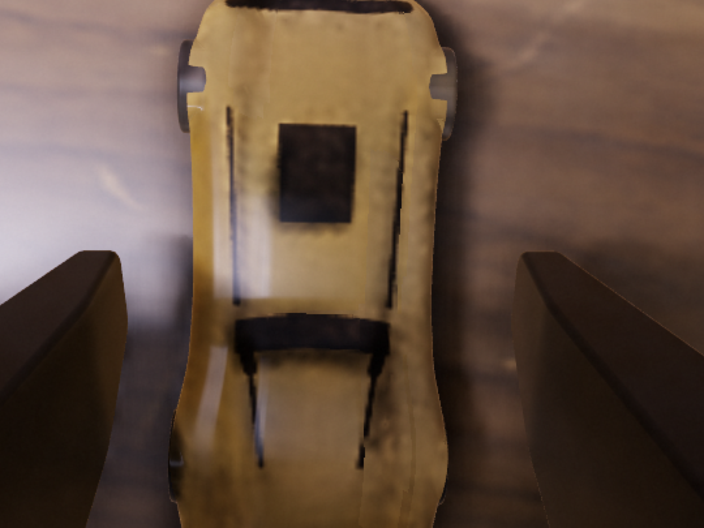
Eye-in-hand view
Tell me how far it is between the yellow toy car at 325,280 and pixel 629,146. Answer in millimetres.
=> 44 mm
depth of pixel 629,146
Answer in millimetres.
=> 124 mm
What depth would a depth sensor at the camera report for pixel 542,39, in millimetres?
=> 123 mm
